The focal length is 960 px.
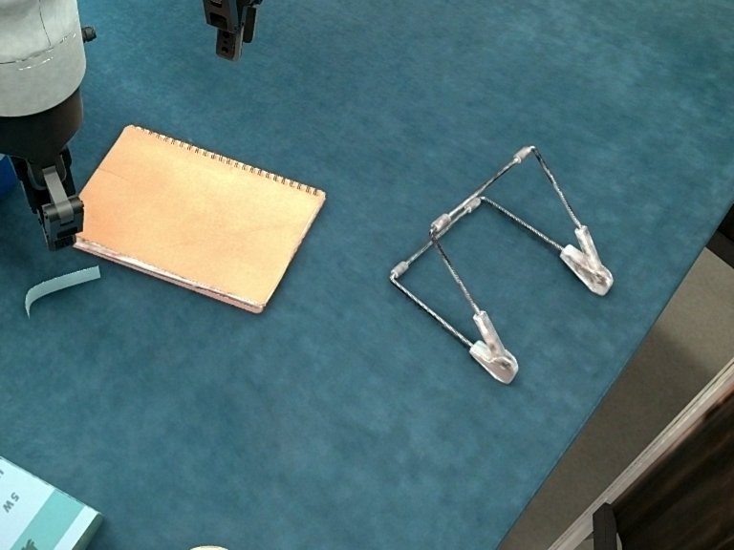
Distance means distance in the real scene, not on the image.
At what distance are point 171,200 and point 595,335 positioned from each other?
0.421 meters

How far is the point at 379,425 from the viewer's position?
2.724 ft

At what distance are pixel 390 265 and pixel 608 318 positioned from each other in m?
0.214

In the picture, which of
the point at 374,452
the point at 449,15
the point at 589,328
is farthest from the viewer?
the point at 449,15

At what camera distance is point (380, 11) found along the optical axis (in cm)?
110.5

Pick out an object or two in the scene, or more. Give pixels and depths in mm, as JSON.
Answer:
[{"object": "tan notebook", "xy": [208, 198], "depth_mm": 922}, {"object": "pale strip", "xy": [38, 289], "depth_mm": 845}, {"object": "wire stand", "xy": [500, 371], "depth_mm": 858}]

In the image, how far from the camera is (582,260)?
3.022 feet

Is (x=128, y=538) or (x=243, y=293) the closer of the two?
(x=128, y=538)

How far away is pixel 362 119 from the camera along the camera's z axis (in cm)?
101.4

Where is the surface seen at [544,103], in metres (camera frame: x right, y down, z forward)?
(0.195, -0.189, 1.060)

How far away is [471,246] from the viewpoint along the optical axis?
94.4 cm

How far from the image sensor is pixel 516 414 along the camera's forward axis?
85.2cm

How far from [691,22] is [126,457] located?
0.833 m

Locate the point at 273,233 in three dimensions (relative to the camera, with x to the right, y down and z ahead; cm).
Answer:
(-8.8, -3.9, 91.0)

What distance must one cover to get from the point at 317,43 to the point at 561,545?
0.736 metres

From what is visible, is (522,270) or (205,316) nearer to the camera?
(205,316)

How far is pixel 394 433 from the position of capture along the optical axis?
2.715 feet

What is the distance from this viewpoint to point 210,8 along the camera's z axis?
2.598 feet
